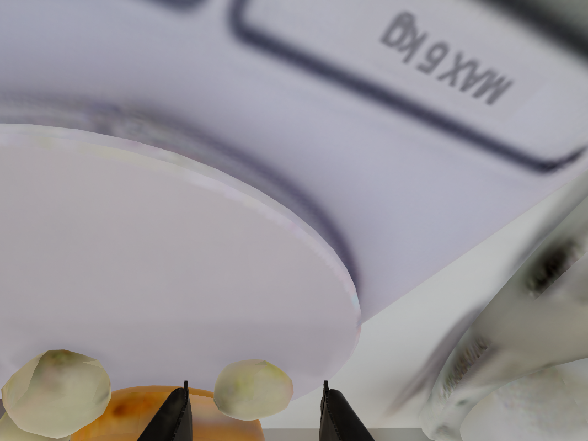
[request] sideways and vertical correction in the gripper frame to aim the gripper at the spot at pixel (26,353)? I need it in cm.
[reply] 6.1 centimetres left, then 1.2 centimetres up
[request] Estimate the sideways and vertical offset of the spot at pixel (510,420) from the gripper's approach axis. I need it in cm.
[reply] 9.0 centimetres right, then 3.2 centimetres down
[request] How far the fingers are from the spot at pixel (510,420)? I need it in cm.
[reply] around 9.8 centimetres
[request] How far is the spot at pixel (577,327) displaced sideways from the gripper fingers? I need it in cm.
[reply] 9.0 centimetres right
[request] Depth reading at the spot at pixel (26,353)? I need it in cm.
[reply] around 9.7 centimetres
